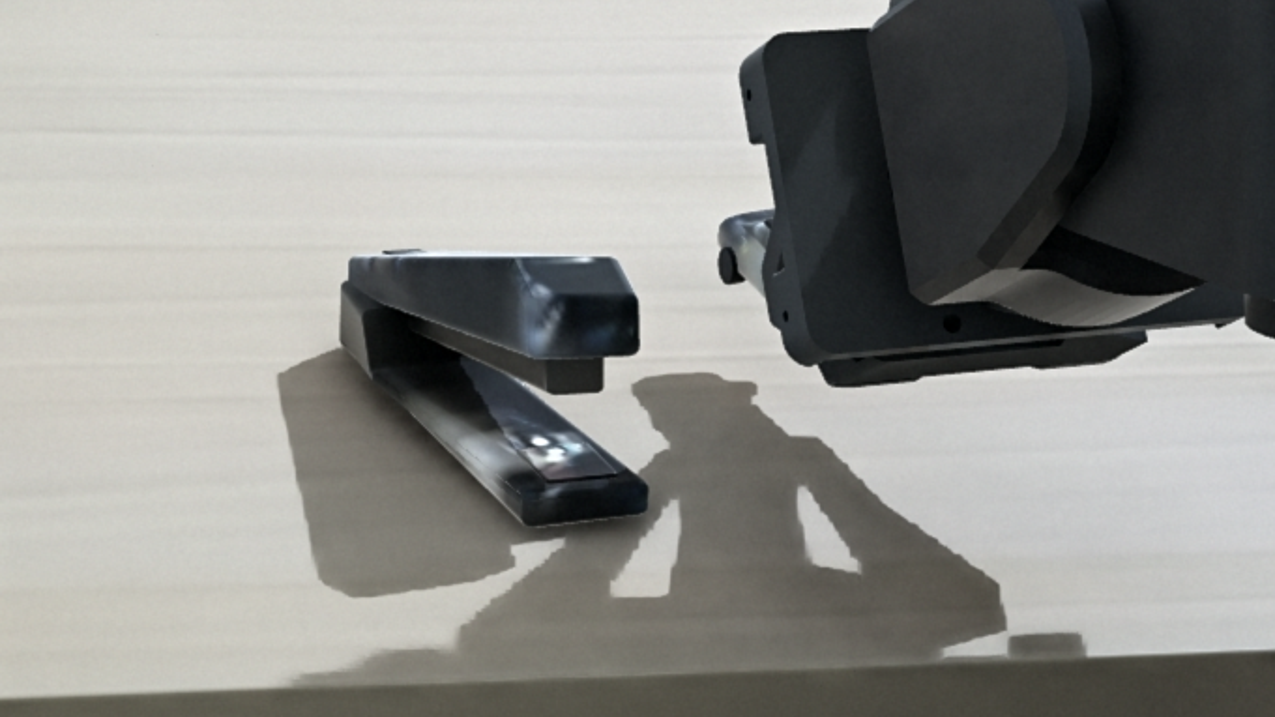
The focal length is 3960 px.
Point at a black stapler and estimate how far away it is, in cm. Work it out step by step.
Pixel: (560, 317)
Opposite edges: (485, 252), (498, 499)
Size in pixels = √((498 - 485)² + (499 - 252)²) = 247 px
Physical size ≈ 5.2 cm
Distance = focal length · physical size / size in pixels = 3960 · 5.2 / 247 = 83.4 cm
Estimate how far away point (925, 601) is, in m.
0.81
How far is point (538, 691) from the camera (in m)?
0.77
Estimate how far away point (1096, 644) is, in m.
0.79
